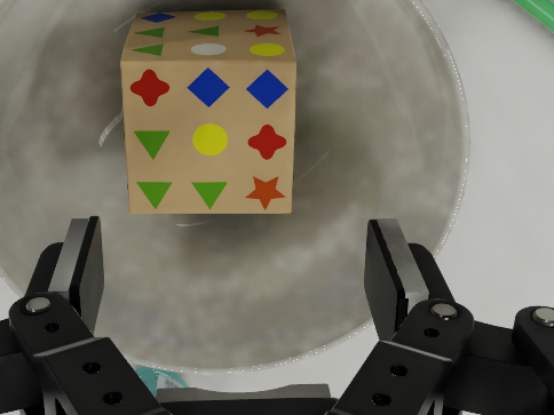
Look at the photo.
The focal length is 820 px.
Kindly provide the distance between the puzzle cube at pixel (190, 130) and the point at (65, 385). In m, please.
About 0.132 meters
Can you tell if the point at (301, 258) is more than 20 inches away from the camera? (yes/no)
No
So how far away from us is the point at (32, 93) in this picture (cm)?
About 27.7 centimeters
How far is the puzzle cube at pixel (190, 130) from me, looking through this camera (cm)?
About 25.5 centimeters
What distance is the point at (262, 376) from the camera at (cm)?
About 38.2 centimeters
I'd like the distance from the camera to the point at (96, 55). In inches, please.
About 11.5 inches
